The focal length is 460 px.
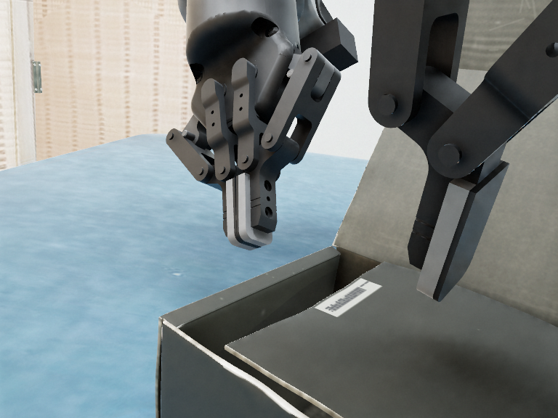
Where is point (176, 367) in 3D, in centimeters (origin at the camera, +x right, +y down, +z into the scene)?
(-3.3, 5.1, 14.6)

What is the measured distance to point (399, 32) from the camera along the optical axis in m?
0.102

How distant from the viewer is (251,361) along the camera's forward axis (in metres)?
0.126

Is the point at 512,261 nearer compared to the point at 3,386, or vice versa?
the point at 512,261

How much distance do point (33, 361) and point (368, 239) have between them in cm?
19.4

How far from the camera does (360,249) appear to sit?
0.215m

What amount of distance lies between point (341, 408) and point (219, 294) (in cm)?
6.9

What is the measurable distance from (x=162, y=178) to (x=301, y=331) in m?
0.540

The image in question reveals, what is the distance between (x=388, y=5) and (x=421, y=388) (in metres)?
0.096

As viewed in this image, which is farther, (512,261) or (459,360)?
(512,261)

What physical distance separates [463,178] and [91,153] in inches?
29.16

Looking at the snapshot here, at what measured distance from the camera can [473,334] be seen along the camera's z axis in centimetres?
15.2

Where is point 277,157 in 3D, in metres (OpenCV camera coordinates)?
(-0.001, -0.028, 0.250)

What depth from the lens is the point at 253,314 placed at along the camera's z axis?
0.177 m

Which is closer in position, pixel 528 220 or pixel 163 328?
pixel 163 328

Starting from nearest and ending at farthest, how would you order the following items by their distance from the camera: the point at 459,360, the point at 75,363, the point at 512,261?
the point at 459,360, the point at 512,261, the point at 75,363

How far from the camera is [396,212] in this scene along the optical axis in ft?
0.695

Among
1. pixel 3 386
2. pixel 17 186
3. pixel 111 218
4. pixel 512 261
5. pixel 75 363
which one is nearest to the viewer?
pixel 512 261

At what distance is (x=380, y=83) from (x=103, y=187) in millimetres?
529

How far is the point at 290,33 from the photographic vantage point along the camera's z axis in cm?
27.9

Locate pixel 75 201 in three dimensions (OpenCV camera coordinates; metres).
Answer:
(-0.230, -0.009, 0.517)

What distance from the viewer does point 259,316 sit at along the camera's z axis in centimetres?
18.1

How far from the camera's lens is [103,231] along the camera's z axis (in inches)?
17.32
